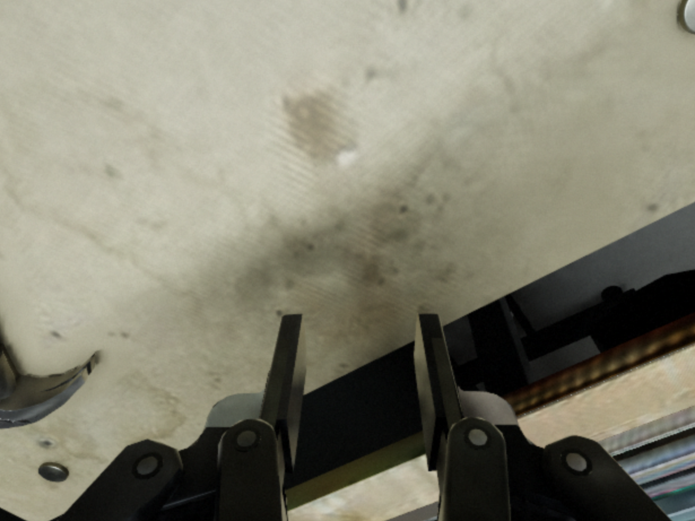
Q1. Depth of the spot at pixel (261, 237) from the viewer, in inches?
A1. 7.0 inches

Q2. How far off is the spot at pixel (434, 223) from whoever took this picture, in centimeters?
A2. 17.2 centimeters

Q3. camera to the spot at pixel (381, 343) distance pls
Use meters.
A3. 0.205 meters

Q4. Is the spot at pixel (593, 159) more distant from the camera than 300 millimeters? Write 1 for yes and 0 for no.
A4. 0

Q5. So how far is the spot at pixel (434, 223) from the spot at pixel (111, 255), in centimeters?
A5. 12.6 centimeters

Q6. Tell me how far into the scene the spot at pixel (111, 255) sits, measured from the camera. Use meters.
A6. 0.185 meters

